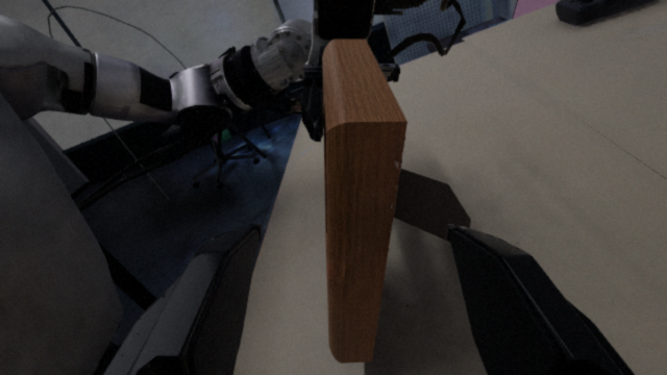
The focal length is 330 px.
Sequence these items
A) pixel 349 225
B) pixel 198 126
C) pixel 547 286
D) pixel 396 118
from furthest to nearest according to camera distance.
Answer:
1. pixel 198 126
2. pixel 349 225
3. pixel 396 118
4. pixel 547 286

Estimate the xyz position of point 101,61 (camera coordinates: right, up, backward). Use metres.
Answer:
(-0.235, 0.127, -0.335)

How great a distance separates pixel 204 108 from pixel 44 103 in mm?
157

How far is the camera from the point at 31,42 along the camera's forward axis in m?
0.294

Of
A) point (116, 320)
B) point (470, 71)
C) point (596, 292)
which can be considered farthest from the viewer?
point (470, 71)

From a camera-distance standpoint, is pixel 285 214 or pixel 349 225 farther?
pixel 285 214

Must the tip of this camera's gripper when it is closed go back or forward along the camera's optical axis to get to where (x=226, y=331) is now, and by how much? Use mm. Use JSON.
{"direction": "back", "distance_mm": 34}

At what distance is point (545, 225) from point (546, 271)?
0.165 ft

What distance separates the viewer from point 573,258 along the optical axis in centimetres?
25.3

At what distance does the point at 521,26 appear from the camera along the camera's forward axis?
28.18 inches

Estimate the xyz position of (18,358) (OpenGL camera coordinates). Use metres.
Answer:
(-0.223, -0.121, -0.234)

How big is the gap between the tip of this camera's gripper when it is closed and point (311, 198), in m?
0.362

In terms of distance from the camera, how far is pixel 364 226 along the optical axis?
143 millimetres

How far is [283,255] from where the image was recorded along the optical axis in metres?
0.386

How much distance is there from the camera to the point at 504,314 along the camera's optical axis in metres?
0.071

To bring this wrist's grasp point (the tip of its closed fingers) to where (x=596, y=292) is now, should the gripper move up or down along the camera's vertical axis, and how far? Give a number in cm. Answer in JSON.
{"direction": "down", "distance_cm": 5.8}

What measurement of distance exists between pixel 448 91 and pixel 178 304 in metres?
0.606

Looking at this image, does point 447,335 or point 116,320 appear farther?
point 116,320

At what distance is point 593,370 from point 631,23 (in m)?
0.718

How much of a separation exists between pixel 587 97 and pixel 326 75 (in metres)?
0.412

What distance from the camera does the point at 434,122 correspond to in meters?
0.513

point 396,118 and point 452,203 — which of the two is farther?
point 452,203

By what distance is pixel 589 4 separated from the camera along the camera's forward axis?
58.2cm

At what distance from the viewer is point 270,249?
406 mm

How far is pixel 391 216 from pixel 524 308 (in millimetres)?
79

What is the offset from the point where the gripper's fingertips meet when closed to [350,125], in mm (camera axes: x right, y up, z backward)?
(-1, 36, -8)

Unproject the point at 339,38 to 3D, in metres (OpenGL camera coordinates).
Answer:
(0.005, 0.122, -0.269)
